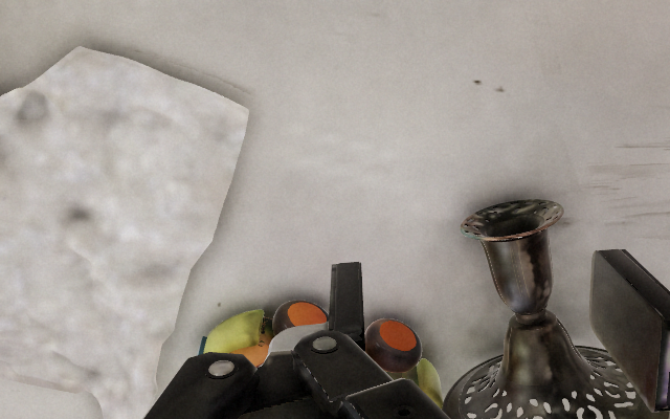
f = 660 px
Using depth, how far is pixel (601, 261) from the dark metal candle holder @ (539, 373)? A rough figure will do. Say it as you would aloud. Thirteen centimetres.
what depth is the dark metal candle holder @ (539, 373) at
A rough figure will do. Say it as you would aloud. Twenty-seven centimetres.
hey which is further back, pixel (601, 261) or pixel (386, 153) Pixel (386, 153).
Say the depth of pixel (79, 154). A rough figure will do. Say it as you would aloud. Twenty-six centimetres.
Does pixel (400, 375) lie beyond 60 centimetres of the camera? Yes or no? No.
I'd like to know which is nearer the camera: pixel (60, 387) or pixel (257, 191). Pixel (257, 191).
